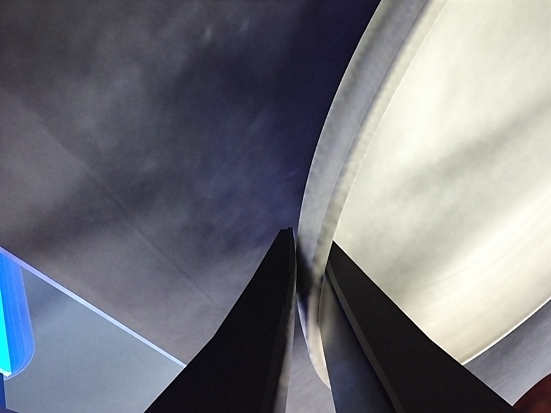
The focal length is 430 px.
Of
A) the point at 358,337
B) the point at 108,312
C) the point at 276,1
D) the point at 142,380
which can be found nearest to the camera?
the point at 358,337

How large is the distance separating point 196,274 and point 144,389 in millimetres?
1471

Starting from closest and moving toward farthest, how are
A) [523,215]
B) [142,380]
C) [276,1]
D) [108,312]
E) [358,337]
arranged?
[358,337], [276,1], [108,312], [523,215], [142,380]

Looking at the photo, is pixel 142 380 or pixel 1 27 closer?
pixel 1 27

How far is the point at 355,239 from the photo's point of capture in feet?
0.410

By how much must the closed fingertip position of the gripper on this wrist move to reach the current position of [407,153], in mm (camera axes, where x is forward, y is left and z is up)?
(16, -28, 22)

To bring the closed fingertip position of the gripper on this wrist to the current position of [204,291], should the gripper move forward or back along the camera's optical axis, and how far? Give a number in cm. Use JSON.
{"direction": "forward", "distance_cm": 3.4}

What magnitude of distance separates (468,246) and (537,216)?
4.7 centimetres

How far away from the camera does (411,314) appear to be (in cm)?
17.3

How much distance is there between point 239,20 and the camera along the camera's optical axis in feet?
0.296

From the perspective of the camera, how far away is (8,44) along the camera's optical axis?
72 mm

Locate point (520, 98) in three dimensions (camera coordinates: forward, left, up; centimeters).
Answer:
(12.9, -7.3, 3.2)

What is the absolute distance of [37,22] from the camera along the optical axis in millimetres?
73

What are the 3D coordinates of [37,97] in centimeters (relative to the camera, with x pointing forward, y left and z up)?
(7.9, 4.4, 2.0)

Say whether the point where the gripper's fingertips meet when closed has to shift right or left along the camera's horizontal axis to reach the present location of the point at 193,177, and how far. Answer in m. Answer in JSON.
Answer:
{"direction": "left", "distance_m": 0.027}

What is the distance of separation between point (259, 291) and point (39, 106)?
0.053 m

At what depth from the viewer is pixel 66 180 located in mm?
91

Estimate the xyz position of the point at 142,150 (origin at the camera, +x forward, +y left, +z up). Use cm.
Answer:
(9.6, 2.9, 1.2)

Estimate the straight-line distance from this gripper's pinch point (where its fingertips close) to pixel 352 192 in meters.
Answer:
0.022

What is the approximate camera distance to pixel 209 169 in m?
0.108

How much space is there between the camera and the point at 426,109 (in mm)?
108

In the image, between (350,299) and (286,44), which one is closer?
(350,299)

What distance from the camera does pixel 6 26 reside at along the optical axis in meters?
0.071

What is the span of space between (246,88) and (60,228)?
52 millimetres

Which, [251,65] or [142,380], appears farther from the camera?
[142,380]

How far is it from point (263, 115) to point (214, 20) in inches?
1.03
